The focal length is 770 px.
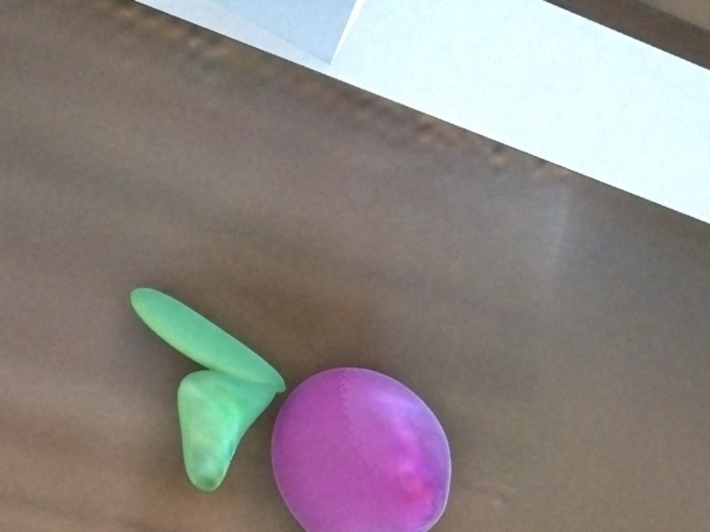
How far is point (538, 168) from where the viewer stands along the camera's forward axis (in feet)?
0.83

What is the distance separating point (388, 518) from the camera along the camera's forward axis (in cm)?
20.2

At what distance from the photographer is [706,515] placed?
0.27 metres

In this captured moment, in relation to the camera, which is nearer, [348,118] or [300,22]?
[348,118]

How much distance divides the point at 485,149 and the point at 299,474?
119 mm

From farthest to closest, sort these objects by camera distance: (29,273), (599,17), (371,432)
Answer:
1. (29,273)
2. (371,432)
3. (599,17)

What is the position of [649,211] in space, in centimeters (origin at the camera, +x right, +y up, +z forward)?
(9.9, 1.8, 25.9)

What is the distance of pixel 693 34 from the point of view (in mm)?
152

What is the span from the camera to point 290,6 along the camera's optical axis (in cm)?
81.2

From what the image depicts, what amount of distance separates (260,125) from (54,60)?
0.212ft

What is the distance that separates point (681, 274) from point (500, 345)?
0.221 ft

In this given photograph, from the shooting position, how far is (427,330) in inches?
9.87

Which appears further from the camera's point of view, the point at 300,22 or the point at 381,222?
the point at 300,22

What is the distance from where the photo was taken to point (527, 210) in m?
0.25

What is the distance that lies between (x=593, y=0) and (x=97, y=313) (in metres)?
0.17

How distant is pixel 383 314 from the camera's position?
24.9 cm

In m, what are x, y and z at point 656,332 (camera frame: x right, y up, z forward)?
(0.102, -0.022, 0.261)

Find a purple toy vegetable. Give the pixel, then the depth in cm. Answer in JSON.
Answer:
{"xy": [389, 456], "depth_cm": 20.2}
